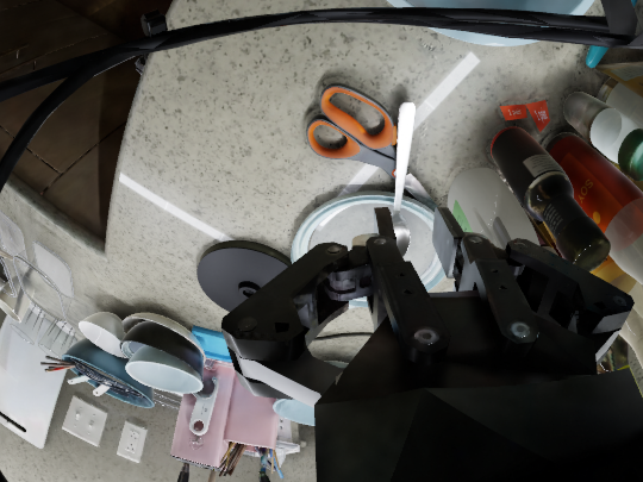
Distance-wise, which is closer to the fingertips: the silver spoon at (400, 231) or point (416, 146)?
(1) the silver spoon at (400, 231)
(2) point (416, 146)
2
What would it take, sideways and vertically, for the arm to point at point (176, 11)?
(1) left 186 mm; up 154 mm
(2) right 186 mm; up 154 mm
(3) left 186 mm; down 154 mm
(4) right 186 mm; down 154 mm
1
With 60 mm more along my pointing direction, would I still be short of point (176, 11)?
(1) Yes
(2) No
1
